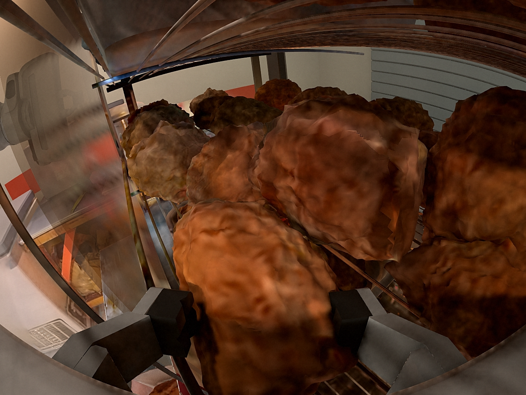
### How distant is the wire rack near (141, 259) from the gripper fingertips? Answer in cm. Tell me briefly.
Estimated at 7.2 cm.

